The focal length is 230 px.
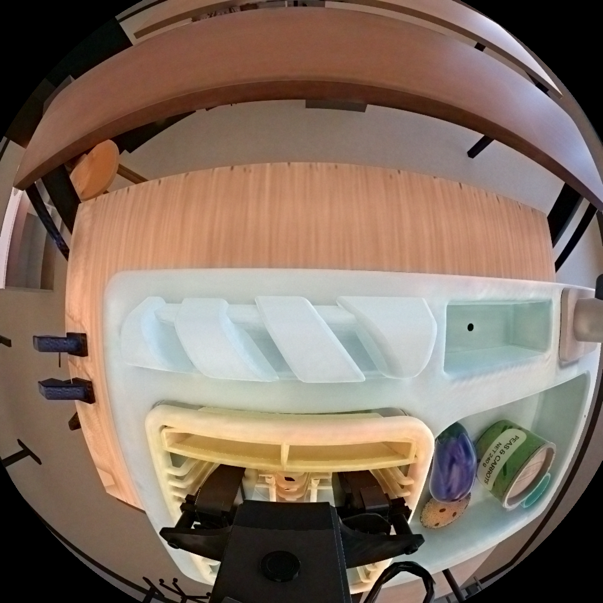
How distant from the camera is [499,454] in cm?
10.8

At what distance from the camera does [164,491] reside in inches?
3.02

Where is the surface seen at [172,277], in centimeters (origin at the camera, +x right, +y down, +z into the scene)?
(-5.3, -1.0, 8.7)

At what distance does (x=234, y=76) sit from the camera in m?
0.078

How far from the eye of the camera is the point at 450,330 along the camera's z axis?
0.123 metres

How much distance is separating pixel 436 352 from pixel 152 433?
0.421 feet

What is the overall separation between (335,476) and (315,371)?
0.076 meters

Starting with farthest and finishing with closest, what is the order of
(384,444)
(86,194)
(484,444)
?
(86,194)
(484,444)
(384,444)

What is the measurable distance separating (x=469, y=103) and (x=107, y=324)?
23.3cm

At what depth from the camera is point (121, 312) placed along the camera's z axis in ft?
0.285

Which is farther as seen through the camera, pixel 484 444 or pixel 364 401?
pixel 484 444

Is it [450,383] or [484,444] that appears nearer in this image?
[450,383]

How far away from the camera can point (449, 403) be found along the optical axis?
0.279 ft

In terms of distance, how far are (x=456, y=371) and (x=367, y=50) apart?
7.27 inches

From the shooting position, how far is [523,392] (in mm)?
85

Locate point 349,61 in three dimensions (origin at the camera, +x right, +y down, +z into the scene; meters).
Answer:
(0.026, -0.131, 0.078)

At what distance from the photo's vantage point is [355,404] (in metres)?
0.085

